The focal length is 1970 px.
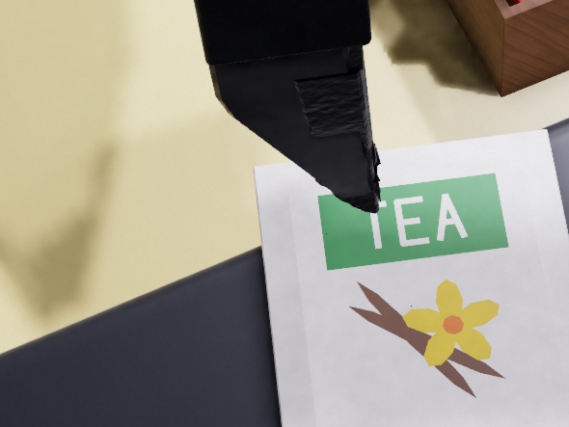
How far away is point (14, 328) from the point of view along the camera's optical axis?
0.70m

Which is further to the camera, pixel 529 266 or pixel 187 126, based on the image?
pixel 187 126

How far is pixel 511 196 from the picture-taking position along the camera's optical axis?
0.41m

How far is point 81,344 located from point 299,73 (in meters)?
0.16

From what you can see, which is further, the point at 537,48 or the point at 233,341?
the point at 537,48

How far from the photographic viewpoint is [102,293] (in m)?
0.70

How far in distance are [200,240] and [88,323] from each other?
296mm

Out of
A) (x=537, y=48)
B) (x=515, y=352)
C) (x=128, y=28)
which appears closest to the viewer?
(x=515, y=352)

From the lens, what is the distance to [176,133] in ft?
2.40

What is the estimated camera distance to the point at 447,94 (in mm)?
732

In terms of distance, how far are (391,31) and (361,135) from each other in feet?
1.51

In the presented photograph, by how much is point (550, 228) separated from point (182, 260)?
310 mm

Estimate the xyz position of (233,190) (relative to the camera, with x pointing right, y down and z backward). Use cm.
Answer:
(-1.8, -0.8, -71.9)

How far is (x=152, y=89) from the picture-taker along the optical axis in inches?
29.26

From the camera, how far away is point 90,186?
0.72m

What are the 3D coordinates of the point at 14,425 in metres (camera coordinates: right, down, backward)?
(-0.055, 0.043, -0.404)

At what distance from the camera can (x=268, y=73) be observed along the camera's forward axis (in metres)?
0.27
